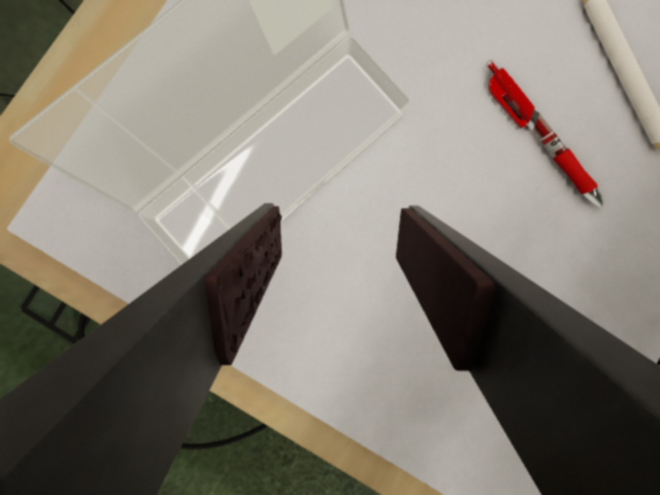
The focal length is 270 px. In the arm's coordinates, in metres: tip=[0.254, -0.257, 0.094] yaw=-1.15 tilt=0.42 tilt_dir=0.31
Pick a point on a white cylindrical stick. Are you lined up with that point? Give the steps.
White cylindrical stick: at (622, 56)
Spot straight below the gripper: (329, 247)
Gap right in the image ~ 0.241 m
Gap up in the image ~ 0.163 m
Image right, in the arm's axes = (cos(yaw), sin(yaw)) = (cos(-1.15), sin(-1.15)) = (0.408, -0.913)
Image up, in the arm's axes = (-sin(yaw), cos(yaw)) = (0.913, 0.408)
Move = gap right * image right + gap up * image up = 0.241 * (0.408, -0.913) + 0.163 * (0.913, 0.408) = (0.247, -0.154) m
New position = tip + move = (0.254, -0.257) + (0.247, -0.154) = (0.501, -0.411) m
Length of the move = sqrt(0.247**2 + (-0.154)**2) = 0.291 m
Lined up (within 0.02 m)? 0.291 >= 0.02, so no
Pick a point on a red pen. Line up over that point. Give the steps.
Red pen: at (504, 84)
Spot straight below the gripper: (329, 247)
Gap right in the image ~ 0.141 m
Gap up in the image ~ 0.135 m
Image right, in the arm's axes = (cos(yaw), sin(yaw)) = (cos(-1.15), sin(-1.15)) = (0.408, -0.913)
Image up, in the arm's axes = (-sin(yaw), cos(yaw)) = (0.913, 0.408)
Move = gap right * image right + gap up * image up = 0.141 * (0.408, -0.913) + 0.135 * (0.913, 0.408) = (0.181, -0.074) m
New position = tip + move = (0.254, -0.257) + (0.181, -0.074) = (0.435, -0.331) m
Length of the move = sqrt(0.181**2 + (-0.074)**2) = 0.196 m
Lined up before moving (within 0.02 m)? 0.196 >= 0.02, so no
